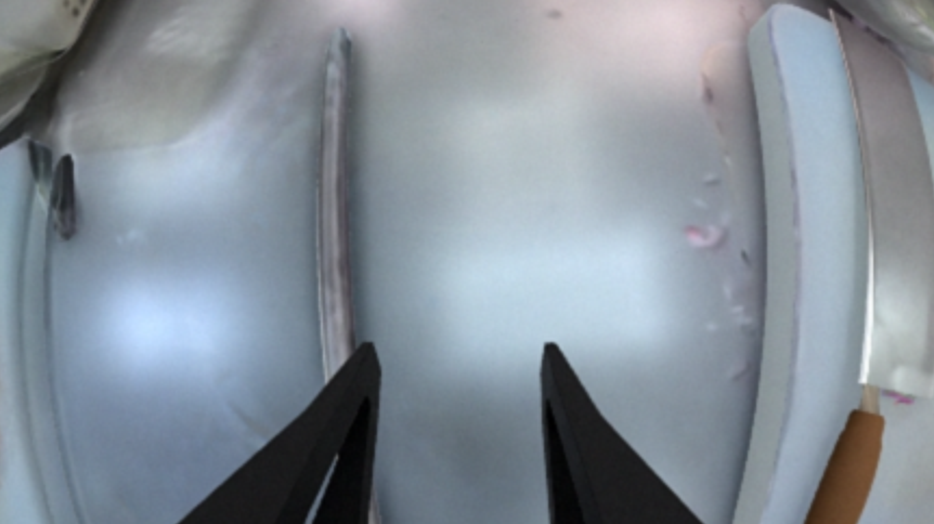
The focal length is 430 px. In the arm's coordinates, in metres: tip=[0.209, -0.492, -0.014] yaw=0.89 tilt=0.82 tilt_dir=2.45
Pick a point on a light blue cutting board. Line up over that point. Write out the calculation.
Light blue cutting board: at (11, 213)
Spot straight below the gripper: (468, 342)
Error right in the image ≈ -0.337 m
Error up in the image ≈ 0.079 m
Image right, in the arm's axes = (cos(yaw), sin(yaw)) = (cos(0.89), sin(0.89)) = (0.629, 0.777)
Image up, in the arm's axes = (-sin(yaw), cos(yaw)) = (-0.777, 0.629)
Move = error right × image right + error up × image up = -0.337 × (0.629, 0.777) + 0.079 × (-0.777, 0.629) = (-0.273, -0.212) m
New position = tip + move = (0.209, -0.492) + (-0.273, -0.212) = (-0.064, -0.704) m
Length of the move = √((-0.273)² + (-0.212)²) = 0.346 m
Lined up before the move (within 0.02 m)? 0.346 ≥ 0.02, so no
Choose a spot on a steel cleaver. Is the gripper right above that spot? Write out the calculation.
Steel cleaver: at (889, 150)
Spot straight below the gripper: (468, 342)
Error right in the image ≈ 0.248 m
Error up in the image ≈ 0.104 m
Image right, in the arm's axes = (cos(yaw), sin(yaw)) = (cos(0.89), sin(0.89)) = (0.629, 0.777)
Image up, in the arm's axes = (-sin(yaw), cos(yaw)) = (-0.777, 0.629)
Move = error right × image right + error up × image up = 0.248 × (0.629, 0.777) + 0.104 × (-0.777, 0.629) = (0.075, 0.258) m
New position = tip + move = (0.209, -0.492) + (0.075, 0.258) = (0.284, -0.234) m
Length of the move = √(0.075² + 0.258²) = 0.269 m
Lined up (within 0.02 m)? 0.269 ≥ 0.02, so no
